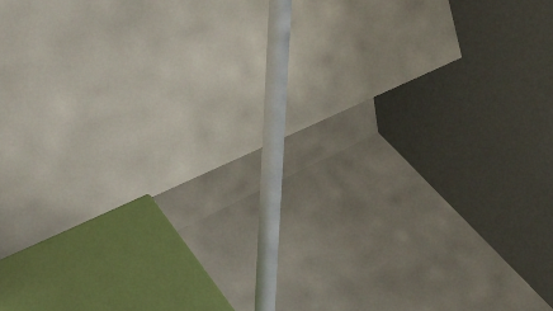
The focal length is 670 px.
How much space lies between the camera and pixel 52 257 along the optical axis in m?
1.477

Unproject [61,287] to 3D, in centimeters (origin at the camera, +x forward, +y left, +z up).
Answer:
(143.5, 46.0, -28.3)

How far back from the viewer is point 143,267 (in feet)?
4.918

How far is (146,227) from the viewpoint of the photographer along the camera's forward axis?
156.6 centimetres

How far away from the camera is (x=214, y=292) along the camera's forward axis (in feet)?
4.881

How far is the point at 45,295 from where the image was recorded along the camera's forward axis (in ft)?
4.651

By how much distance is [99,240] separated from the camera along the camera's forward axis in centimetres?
152.4

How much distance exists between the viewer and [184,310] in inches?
57.02

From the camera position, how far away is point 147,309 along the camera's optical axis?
56.54 inches

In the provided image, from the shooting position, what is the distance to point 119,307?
1.428 metres

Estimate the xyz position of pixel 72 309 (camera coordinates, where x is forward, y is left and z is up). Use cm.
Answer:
(140.8, 42.8, -32.3)
